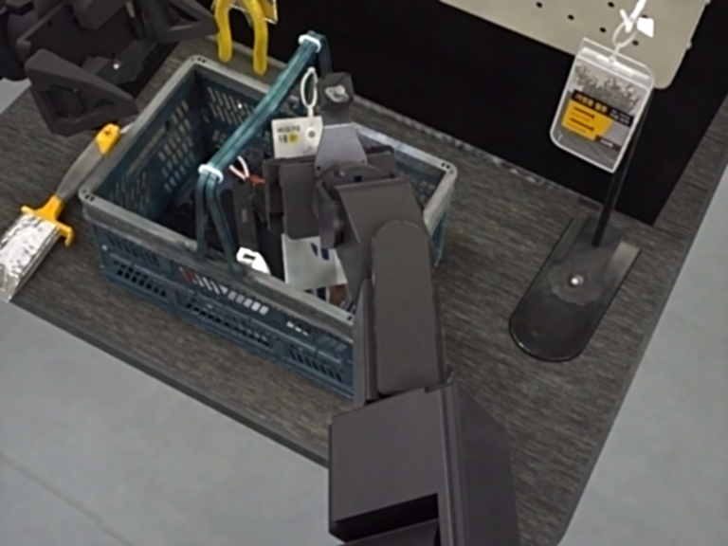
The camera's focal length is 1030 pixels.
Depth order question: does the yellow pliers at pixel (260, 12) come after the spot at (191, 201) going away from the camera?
No.
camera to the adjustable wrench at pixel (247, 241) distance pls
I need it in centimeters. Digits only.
106.5
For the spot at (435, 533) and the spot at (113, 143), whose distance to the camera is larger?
spot at (113, 143)
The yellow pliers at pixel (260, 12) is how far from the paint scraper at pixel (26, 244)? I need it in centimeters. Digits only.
35.0
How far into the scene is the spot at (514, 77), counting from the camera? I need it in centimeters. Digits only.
106.0
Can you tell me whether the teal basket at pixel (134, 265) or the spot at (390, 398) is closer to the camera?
spot at (390, 398)
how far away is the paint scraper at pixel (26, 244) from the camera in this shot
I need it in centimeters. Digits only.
106.9
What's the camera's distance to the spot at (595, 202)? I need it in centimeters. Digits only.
114.1
